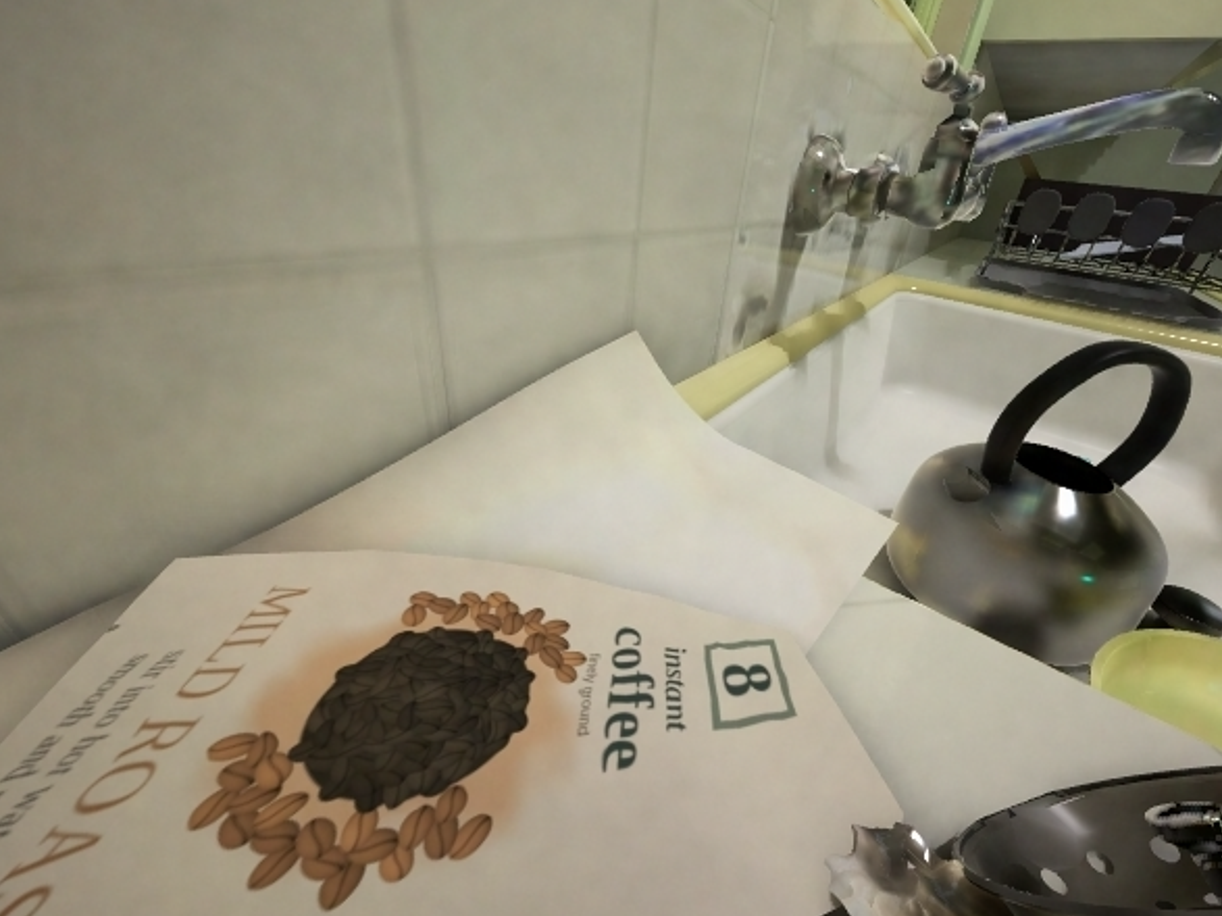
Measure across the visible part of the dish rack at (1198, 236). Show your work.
True size ~ 14.7 cm
Edges: (1135, 318), (1148, 200)
Size in the image = sqrt((1148 - 1135)**2 + (318 - 200)**2) = 119 px
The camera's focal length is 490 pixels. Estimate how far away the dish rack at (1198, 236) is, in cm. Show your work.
Depth = focal length * true size / size in the image = 490 * 14.7 / 119 = 60.5 cm
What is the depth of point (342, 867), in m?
0.075
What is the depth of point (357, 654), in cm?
10.3
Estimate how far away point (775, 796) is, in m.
0.101
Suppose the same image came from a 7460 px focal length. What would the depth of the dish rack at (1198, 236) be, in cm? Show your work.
Depth = focal length * true size / size in the image = 7460 * 14.7 / 119 = 921.5 cm
